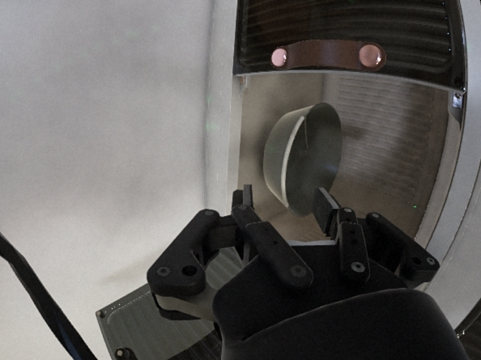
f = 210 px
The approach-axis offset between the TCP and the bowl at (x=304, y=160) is 9 inches.
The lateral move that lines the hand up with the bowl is 3 inches to the right.
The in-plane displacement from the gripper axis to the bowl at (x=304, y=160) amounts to 3 inches to the right and 1 inch down.
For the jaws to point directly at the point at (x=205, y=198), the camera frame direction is down.
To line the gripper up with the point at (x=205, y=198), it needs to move 3 inches to the left.
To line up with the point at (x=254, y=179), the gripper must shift left.
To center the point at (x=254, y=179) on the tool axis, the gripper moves 1 inch to the left and 2 inches down.
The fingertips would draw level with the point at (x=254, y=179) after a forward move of 6 inches.
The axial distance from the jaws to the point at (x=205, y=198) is 4 inches.
